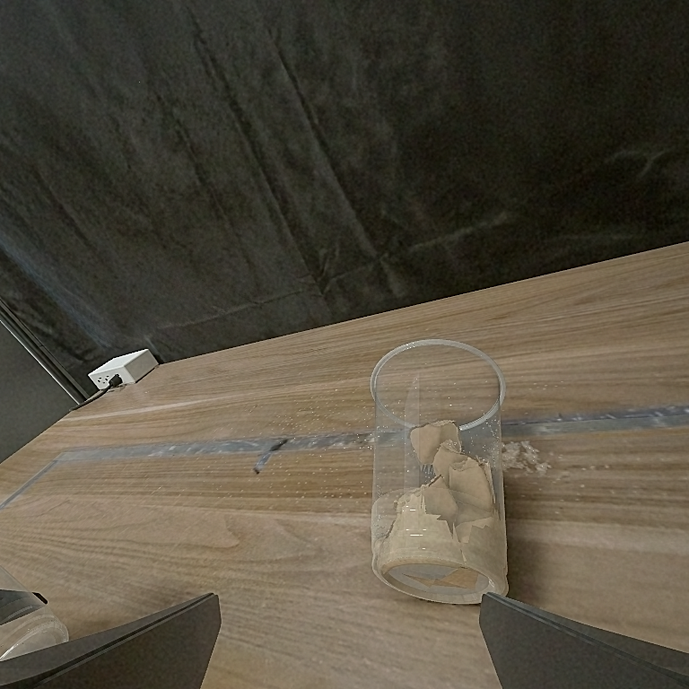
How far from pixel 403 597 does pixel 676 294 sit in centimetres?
34.2

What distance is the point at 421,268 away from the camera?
0.502m

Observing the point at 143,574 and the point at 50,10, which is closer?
the point at 143,574

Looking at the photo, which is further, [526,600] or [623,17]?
[623,17]

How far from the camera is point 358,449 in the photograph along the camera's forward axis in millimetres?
309

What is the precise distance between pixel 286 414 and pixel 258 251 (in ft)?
0.943

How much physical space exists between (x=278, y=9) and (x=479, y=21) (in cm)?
21.9

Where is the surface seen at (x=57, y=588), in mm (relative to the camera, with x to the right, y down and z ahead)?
(-252, 214, 312)

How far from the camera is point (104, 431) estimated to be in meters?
0.595

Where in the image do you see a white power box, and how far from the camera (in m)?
(143, 365), 0.780 m

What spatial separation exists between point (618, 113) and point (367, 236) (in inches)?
11.67

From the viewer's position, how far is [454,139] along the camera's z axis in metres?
0.413

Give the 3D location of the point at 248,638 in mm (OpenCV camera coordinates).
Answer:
(-56, 173, 208)

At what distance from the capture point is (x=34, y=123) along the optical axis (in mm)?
554

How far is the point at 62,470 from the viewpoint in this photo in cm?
52.6

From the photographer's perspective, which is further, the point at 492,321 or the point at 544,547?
the point at 492,321

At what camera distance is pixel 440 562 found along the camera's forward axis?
0.153 meters

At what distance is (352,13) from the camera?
15.07 inches
